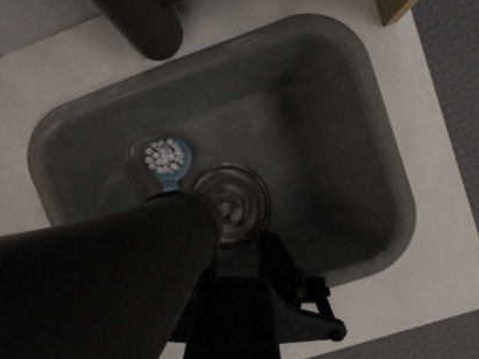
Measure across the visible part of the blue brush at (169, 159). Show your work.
True size: about 4.0 cm
Edge pixels: (160, 139), (179, 179)
Size in the image = sqrt((179 - 160)^2 + (179 - 139)^2) = 44 px
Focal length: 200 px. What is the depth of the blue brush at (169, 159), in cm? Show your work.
Depth = focal length * true size / size in the image = 200 * 4.0 / 44 = 18.2 cm
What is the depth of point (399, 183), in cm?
12.9
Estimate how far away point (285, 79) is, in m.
0.183
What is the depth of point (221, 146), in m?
0.201
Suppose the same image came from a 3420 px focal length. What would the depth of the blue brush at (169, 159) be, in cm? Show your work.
Depth = focal length * true size / size in the image = 3420 * 4.0 / 44 = 310.9 cm
